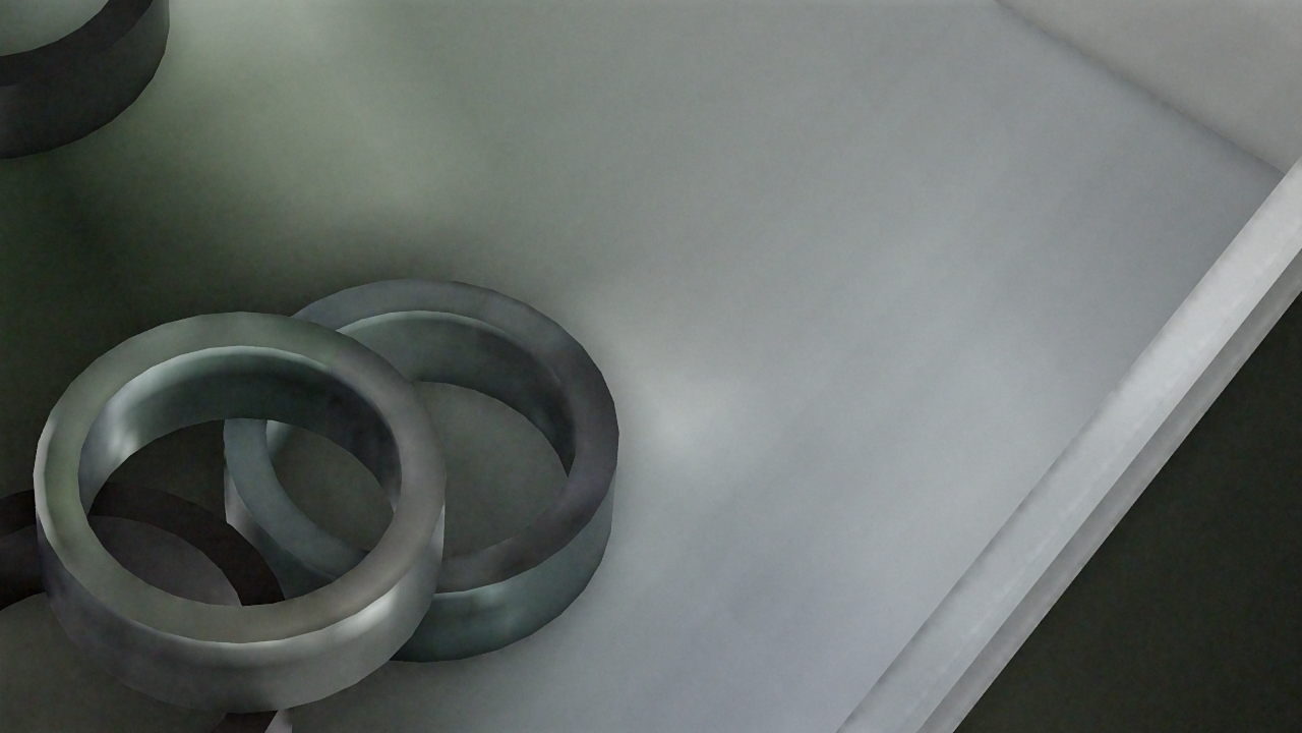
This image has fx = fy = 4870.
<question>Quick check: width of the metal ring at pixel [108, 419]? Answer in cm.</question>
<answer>about 5.2 centimeters</answer>
